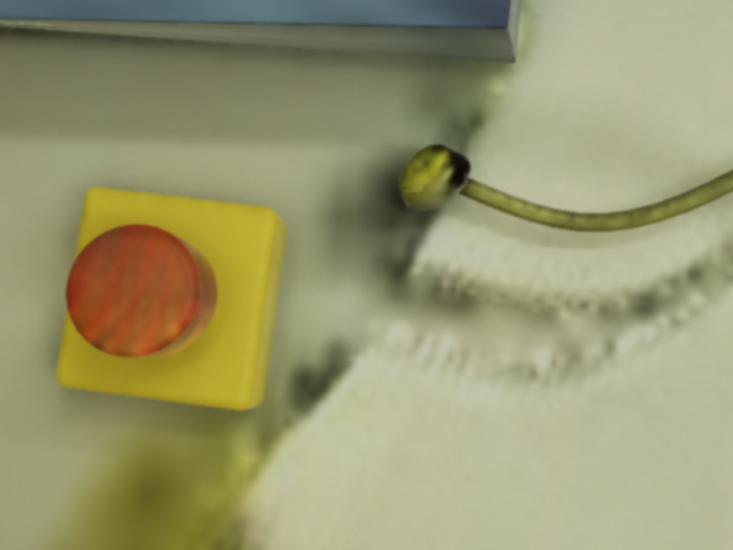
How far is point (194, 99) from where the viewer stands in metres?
0.362

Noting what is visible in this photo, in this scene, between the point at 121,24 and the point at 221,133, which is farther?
the point at 221,133

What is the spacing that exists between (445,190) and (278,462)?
0.379 feet

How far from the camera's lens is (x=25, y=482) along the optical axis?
0.350 m

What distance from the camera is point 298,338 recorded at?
35.1 cm

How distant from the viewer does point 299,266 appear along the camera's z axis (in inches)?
13.93

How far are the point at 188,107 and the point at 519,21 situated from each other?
0.129 m

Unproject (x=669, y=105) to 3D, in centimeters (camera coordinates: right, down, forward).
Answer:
(11.3, -6.3, 35.4)

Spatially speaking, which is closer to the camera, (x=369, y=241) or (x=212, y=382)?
(x=212, y=382)

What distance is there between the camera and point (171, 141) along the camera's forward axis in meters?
0.361

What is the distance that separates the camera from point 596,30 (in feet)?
1.177

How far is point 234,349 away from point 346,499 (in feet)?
0.234

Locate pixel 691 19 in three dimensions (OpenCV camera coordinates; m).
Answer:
(0.122, -0.096, 0.357)

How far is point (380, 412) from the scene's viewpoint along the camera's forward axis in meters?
0.347

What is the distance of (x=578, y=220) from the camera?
0.336 m

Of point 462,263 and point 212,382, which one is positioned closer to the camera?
point 212,382

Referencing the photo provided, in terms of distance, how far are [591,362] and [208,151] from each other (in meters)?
0.162
